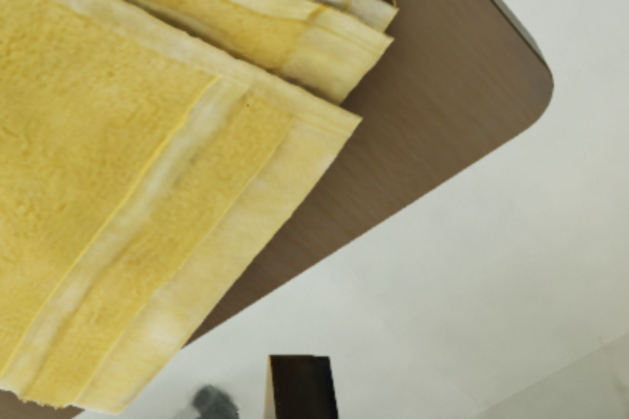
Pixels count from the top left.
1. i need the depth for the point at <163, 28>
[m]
0.29 m
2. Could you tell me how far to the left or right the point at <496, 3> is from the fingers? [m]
0.10 m to the right
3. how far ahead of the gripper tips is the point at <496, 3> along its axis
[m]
0.19 m
